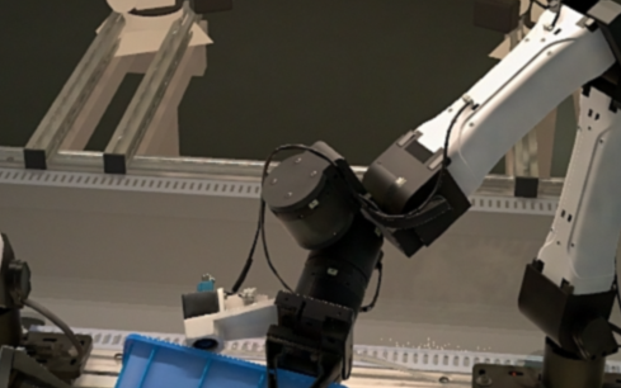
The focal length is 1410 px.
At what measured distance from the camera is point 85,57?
86.16 inches

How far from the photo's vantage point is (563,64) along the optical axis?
1.214 m

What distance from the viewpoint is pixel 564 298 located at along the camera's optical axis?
1339 millimetres

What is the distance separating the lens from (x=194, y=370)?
1.153 m

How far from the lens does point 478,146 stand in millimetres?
1205

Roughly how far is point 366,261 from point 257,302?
0.323 feet

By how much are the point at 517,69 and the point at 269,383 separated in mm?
345

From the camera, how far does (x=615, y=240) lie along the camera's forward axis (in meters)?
1.344

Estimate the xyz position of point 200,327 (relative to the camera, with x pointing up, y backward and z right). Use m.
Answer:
(-0.111, -1.158, -0.091)

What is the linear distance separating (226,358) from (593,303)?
39.9 centimetres

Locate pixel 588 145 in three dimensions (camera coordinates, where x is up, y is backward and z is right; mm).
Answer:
(45, -1304, 256)

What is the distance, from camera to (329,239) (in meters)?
1.166

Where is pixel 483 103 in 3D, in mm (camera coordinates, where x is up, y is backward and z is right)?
(77, -1210, 147)

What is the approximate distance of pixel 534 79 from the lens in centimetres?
120.9

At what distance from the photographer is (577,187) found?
4.331 feet
